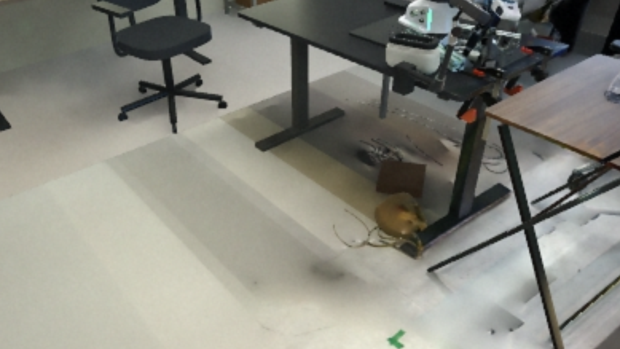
1. For this image, determine the depth of the yellow bag @ column 402, row 212. Say it as you would aloud.
two hundred thirty-three centimetres
2. Estimate the camera's range to the spot at pixel column 244, row 93. Say it as you would aloud.
three hundred forty-one centimetres
3. From where the camera is, is the spot at pixel column 206, row 281 the more distant one compared to the spot at pixel column 325, row 94? Write 1 for yes and 0 for no.
0
4. depth from camera for the spot at pixel column 125, row 306
Say it as you would aloud.
one hundred ninety-six centimetres
5. Report the depth value at the spot at pixel column 356, row 126. Say it as you would aloud.
three hundred seven centimetres
6. Using depth, how far is the yellow bag @ column 402, row 212 from the spot at pixel column 26, row 265? Say it as you would aloud.
one hundred fifty-five centimetres
7. Estimate depth: the spot at pixel column 26, row 265. Say it as you would aloud.
two hundred twelve centimetres
